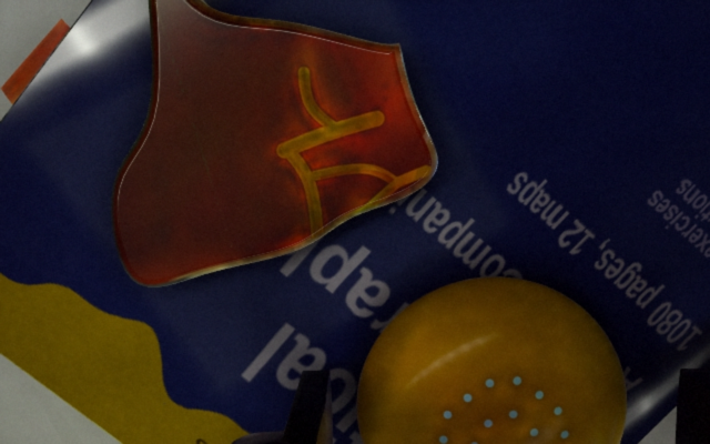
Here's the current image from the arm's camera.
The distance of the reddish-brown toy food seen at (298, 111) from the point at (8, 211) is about 8.1 cm.
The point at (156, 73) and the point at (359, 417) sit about 9.6 cm from each other.
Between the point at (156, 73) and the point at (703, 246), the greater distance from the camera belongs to the point at (703, 246).
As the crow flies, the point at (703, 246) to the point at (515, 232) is 4.8 cm.
